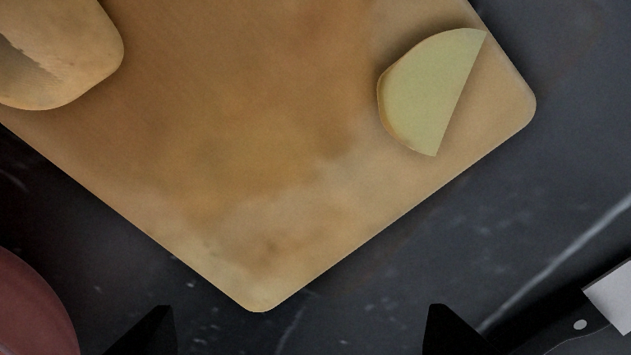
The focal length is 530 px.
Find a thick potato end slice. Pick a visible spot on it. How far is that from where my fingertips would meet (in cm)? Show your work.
Where the fingertips would meet: pixel (301, 326), depth ~ 11.0 cm
Thick potato end slice: pixel (414, 92), depth ~ 19.1 cm
Forward = object depth - fingertip depth = 19.1 - 11.0 = 8.1 cm
Right of the fingertips ~ 3.9 cm
Down from the fingertips ~ -6.2 cm
Total distance = sqrt(forward**2 + right**2 + down**2) = sqrt(8.1**2 + 3.9**2 + (-6.2)**2) = 10.9 cm
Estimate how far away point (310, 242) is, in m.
0.235
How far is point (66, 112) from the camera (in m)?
0.201
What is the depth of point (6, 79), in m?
0.165
